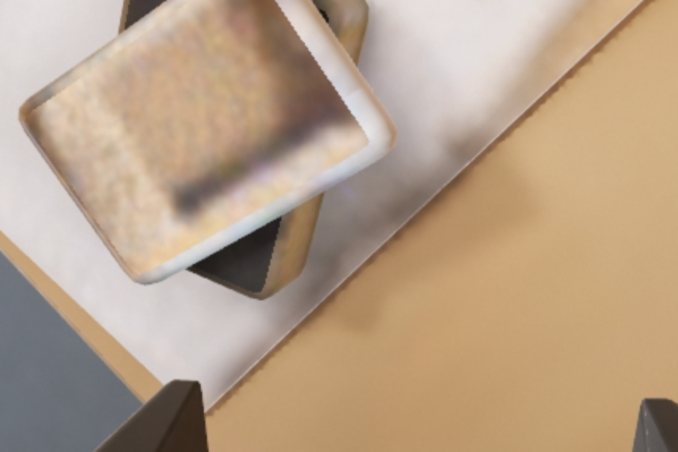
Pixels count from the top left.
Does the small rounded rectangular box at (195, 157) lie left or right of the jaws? left
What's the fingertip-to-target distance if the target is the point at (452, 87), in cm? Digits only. 15.9
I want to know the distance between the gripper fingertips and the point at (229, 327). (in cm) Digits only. 19.8
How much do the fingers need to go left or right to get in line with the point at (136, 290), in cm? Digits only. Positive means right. -8.2
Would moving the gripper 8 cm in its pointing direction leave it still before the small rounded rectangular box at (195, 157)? yes
